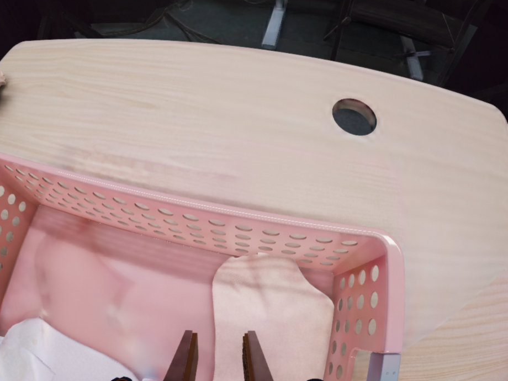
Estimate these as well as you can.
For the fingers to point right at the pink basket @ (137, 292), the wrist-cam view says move up.
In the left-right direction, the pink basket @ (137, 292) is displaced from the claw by 6.3 centimetres left.
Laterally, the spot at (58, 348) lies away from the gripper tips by 12.5 centimetres left.
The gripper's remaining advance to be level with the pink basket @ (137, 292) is 4.4 centimetres.
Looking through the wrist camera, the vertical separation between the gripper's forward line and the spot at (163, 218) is 7.9 centimetres up.
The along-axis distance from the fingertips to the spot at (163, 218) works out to 1.7 centimetres.
